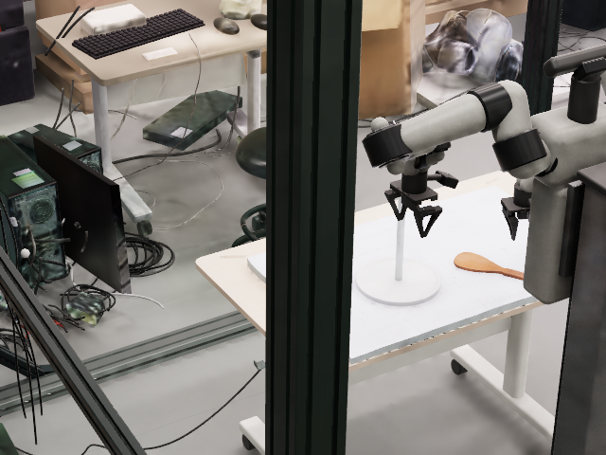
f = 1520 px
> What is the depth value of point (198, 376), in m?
4.48 m.
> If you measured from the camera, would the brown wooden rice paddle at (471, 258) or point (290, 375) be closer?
Point (290, 375).
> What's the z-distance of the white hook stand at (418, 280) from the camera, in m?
3.73 m.
